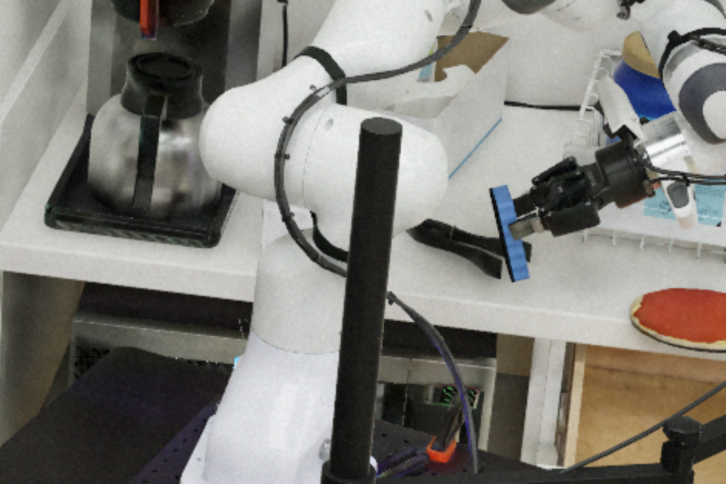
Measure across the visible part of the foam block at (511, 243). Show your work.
Real size ≈ 11.3 cm
Opposite edges: (498, 186), (520, 280)
Size in pixels = √((520 − 498)² + (280 − 186)²) = 97 px
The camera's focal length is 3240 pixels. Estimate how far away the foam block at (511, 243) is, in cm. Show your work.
Depth = focal length × real size / size in pixels = 3240 × 11.3 / 97 = 377.4 cm
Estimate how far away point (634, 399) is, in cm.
396.6
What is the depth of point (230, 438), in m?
3.248
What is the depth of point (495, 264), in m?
3.865
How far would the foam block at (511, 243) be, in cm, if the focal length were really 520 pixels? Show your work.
Depth = focal length × real size / size in pixels = 520 × 11.3 / 97 = 60.6 cm
